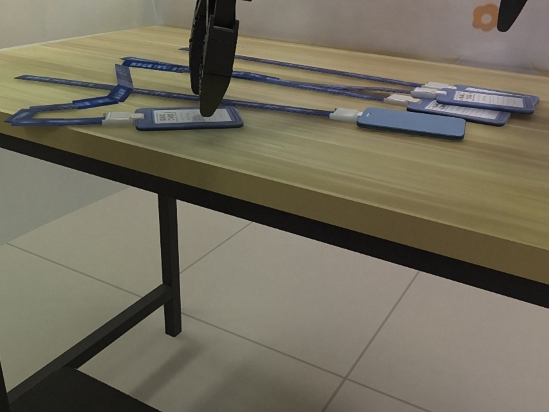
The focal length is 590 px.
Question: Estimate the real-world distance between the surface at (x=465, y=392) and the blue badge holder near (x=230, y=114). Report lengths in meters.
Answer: about 0.99 m

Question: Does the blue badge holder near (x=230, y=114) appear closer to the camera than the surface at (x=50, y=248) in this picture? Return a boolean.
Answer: true

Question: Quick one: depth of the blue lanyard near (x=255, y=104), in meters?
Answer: about 0.68 m

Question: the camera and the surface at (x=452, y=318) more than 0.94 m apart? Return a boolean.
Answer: true

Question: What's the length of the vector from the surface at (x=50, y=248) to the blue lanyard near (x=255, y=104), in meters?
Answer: about 1.37 m

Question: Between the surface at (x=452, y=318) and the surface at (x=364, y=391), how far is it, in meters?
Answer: about 0.40 m

